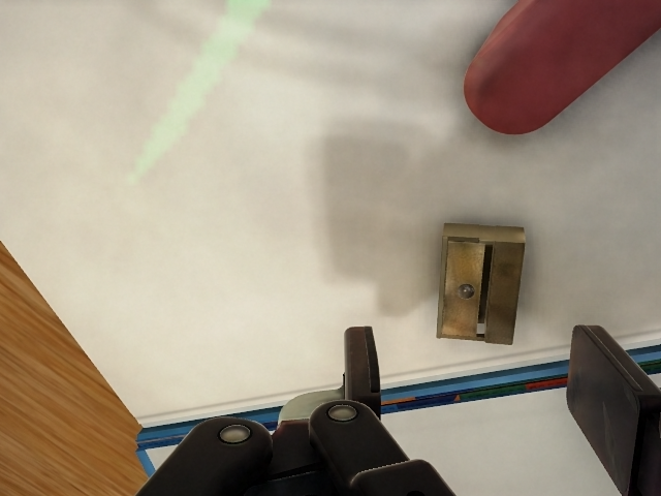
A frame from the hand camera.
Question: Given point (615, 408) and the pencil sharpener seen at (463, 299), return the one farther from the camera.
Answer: pencil sharpener seen at (463, 299)

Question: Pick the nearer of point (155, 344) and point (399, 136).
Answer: point (399, 136)

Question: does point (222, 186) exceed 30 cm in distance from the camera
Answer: no

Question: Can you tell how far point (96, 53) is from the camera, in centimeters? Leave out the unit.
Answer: 16

